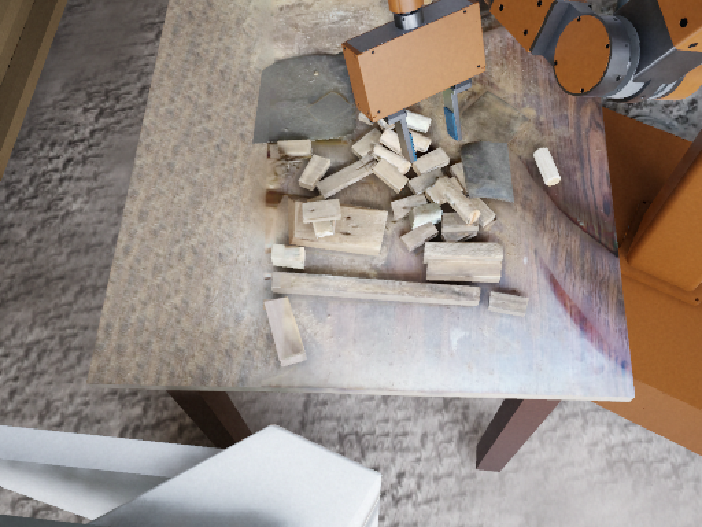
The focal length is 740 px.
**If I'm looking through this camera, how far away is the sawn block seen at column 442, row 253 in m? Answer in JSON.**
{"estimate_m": 0.925}

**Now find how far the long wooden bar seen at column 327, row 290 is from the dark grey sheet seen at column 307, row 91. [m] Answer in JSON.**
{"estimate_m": 0.324}

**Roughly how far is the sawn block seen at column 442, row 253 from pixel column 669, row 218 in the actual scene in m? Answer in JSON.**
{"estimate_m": 0.560}

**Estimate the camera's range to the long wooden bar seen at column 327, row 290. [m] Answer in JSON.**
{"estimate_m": 0.913}

